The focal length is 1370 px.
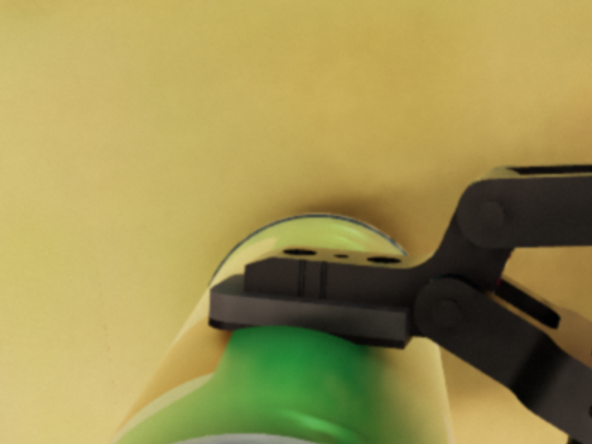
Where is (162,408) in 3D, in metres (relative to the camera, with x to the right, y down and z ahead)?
(-0.020, 0.028, 0.209)

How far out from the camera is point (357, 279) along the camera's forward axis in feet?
0.808

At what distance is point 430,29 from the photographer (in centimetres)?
38.9

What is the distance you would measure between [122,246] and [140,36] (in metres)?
0.061

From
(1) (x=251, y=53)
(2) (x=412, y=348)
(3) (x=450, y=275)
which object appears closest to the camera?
(3) (x=450, y=275)

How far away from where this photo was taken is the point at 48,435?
41.4 cm

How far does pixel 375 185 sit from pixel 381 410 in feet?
0.622

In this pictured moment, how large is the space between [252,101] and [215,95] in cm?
1.1

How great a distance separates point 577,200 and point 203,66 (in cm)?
18.5

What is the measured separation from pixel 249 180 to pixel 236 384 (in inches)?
7.61

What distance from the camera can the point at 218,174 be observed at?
1.308 feet

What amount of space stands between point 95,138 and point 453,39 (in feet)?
0.352

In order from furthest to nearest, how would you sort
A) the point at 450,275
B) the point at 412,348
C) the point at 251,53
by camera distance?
the point at 251,53 → the point at 412,348 → the point at 450,275

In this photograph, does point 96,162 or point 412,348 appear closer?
point 412,348

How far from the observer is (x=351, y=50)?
391 millimetres

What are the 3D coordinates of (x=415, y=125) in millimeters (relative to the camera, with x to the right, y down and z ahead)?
(35, -28, 393)

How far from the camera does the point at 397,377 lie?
239 mm

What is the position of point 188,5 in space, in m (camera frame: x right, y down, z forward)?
(-0.031, -0.062, 0.392)

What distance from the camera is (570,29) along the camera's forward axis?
386 mm

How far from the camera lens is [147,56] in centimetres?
39.5

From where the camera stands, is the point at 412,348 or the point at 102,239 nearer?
the point at 412,348

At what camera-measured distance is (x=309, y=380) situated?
0.696 ft
